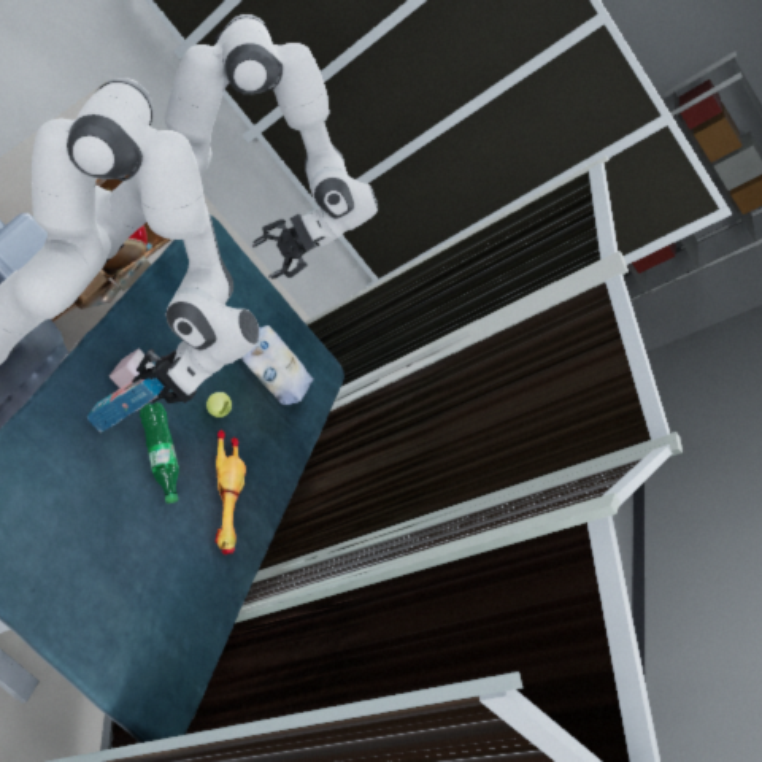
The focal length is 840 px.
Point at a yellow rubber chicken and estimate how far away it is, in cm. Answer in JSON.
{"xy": [229, 492], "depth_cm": 213.3}
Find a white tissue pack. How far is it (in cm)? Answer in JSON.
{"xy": [273, 351], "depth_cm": 243.1}
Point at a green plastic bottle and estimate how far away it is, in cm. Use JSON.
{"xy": [164, 451], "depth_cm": 201.2}
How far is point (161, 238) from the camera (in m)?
3.121
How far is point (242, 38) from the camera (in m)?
1.746
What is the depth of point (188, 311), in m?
1.598
